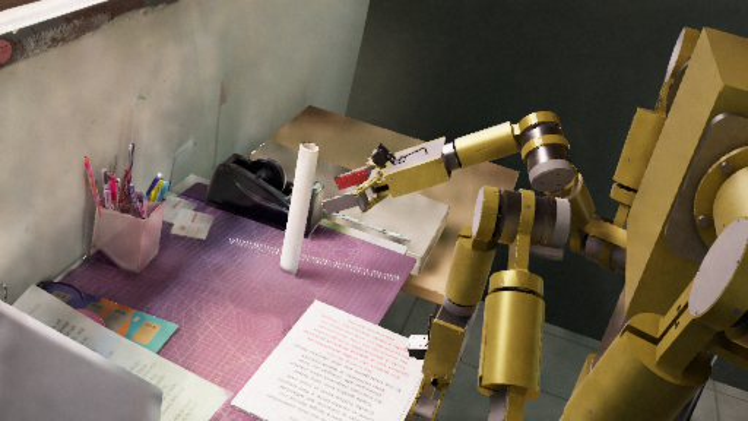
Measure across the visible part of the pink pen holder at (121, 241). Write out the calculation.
Actual size ≈ 10.3 cm
Opposite edges: (93, 226), (158, 236)
Size in pixels = √((158 − 93)² + (236 − 226)²) = 66 px
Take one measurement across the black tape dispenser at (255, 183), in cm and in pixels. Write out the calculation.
Actual size ≈ 11.6 cm
Opposite edges: (244, 217), (264, 156)
Size in pixels = √((264 − 244)² + (217 − 156)²) = 64 px
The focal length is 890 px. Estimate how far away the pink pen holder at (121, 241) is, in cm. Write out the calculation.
Distance = focal length × actual size / size in pixels = 890 × 10.3 / 66 = 138.9 cm
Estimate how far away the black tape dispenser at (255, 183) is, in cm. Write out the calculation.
Distance = focal length × actual size / size in pixels = 890 × 11.6 / 64 = 161.3 cm
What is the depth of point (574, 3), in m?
2.56
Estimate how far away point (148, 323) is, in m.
1.27
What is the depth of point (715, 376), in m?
2.88
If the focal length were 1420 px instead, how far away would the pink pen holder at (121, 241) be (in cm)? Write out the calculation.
Distance = focal length × actual size / size in pixels = 1420 × 10.3 / 66 = 221.6 cm
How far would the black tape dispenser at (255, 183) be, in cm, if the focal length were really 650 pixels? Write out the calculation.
Distance = focal length × actual size / size in pixels = 650 × 11.6 / 64 = 117.8 cm
